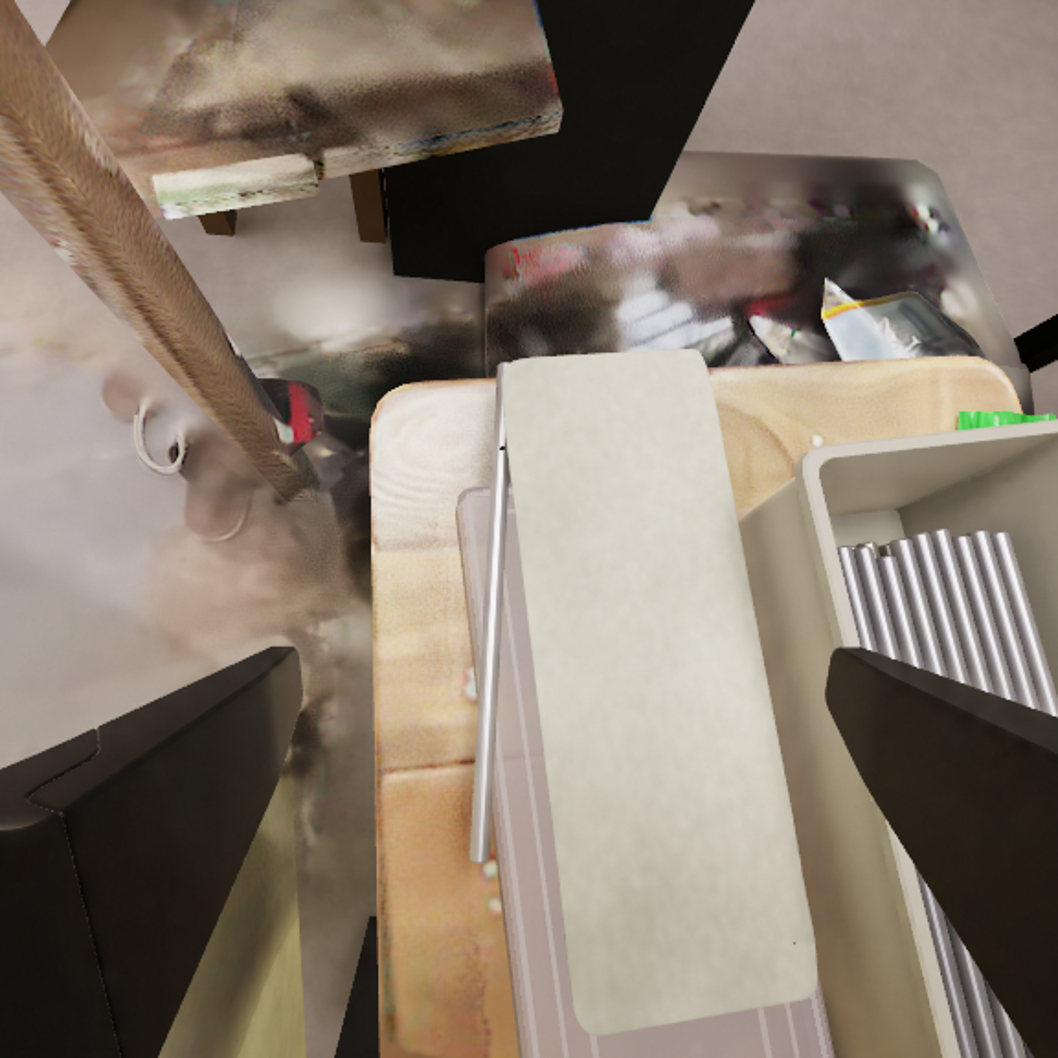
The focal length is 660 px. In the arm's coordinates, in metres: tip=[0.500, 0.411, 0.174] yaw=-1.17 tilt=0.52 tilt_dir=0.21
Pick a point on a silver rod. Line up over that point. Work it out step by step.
Silver rod: pixel (943, 548)
Where the gripper would land: (486, 672)
Error right in the picture ≈ 0.172 m
Error up in the picture ≈ 0.047 m
Picture right, in the arm's axes = (cos(yaw), sin(yaw)) = (cos(-1.17), sin(-1.17)) = (0.390, -0.921)
Picture up, in the arm's axes = (-sin(yaw), cos(yaw)) = (0.921, 0.390)
Move = error right · picture right + error up · picture up = 0.172 · (0.390, -0.921) + 0.047 · (0.921, 0.390) = (0.110, -0.140) m
Target = tip + move = (0.500, 0.411) + (0.110, -0.140) = (0.610, 0.271) m
Distance to move = √(0.110² + (-0.140)²) = 0.178 m
Lined up before the move (within 0.02 m)? 0.178 ≥ 0.02, so no
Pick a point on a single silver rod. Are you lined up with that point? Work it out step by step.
Single silver rod: pixel (485, 783)
Where the gripper would land: (486, 672)
Error right in the picture ≈ 0.000 m
Error up in the picture ≈ -0.042 m
Picture right, in the arm's axes = (cos(yaw), sin(yaw)) = (cos(-1.17), sin(-1.17)) = (0.390, -0.921)
Picture up, in the arm's axes = (-sin(yaw), cos(yaw)) = (0.921, 0.390)
Move = error right · picture right + error up · picture up = 0.000 · (0.390, -0.921) + (-0.042) · (0.921, 0.390) = (-0.039, -0.016) m
Target = tip + move = (0.500, 0.411) + (-0.039, -0.016) = (0.461, 0.395) m
Distance to move = √((-0.039)² + (-0.016)²) = 0.042 m
Lined up (within 0.02 m)? 0.042 ≥ 0.02, so no
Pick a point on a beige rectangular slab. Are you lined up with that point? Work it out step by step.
Beige rectangular slab: pixel (632, 748)
Where the gripper would land: (486, 672)
Error right in the picture ≈ 0.055 m
Error up in the picture ≈ -0.029 m
Picture right, in the arm's axes = (cos(yaw), sin(yaw)) = (cos(-1.17), sin(-1.17)) = (0.390, -0.921)
Picture up, in the arm's axes = (-sin(yaw), cos(yaw)) = (0.921, 0.390)
Move = error right · picture right + error up · picture up = 0.055 · (0.390, -0.921) + (-0.029) · (0.921, 0.390) = (-0.005, -0.062) m
Target = tip + move = (0.500, 0.411) + (-0.005, -0.062) = (0.495, 0.349) m
Distance to move = √((-0.005)² + (-0.062)²) = 0.062 m
Lined up (within 0.02 m)? 0.062 ≥ 0.02, so no
